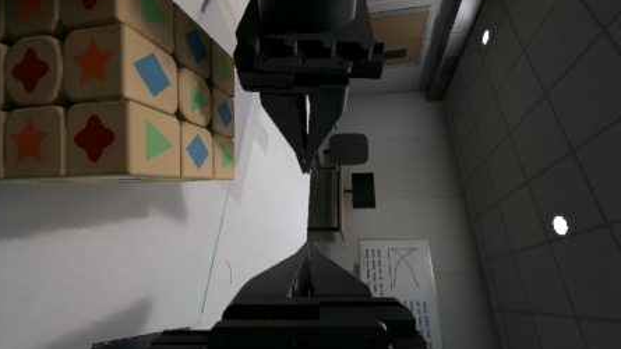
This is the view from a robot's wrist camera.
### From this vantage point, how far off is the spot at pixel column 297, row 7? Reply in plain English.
12 cm from the camera.

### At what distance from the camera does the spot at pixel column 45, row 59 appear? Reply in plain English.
Roughly 11 cm.

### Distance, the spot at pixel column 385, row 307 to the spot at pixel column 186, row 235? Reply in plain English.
That's roughly 24 cm.

